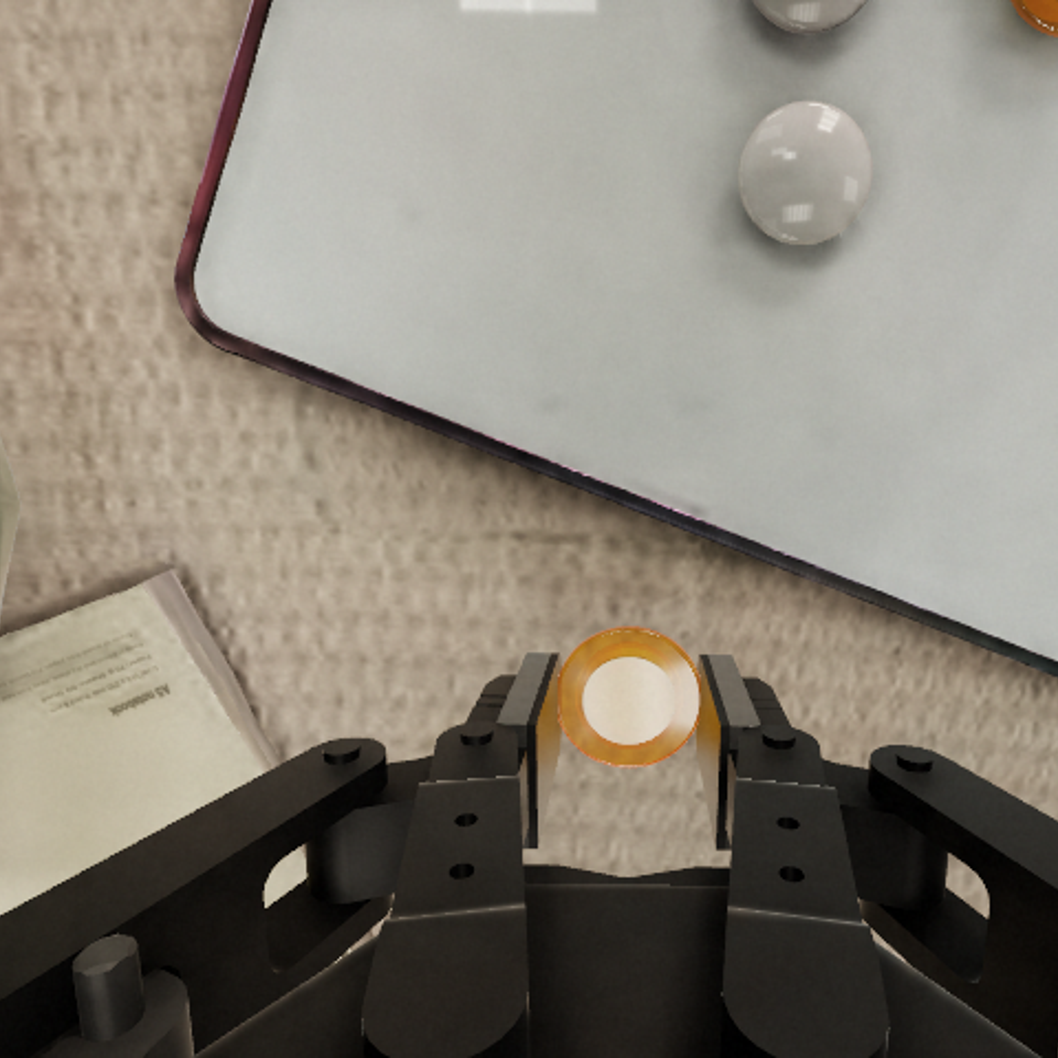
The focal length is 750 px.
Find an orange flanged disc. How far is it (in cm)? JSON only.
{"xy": [613, 682], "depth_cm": 15.0}
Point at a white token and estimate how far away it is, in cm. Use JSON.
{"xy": [812, 150], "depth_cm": 15.8}
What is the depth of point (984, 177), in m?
0.170
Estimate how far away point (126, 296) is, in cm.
17.8
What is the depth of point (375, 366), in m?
0.176
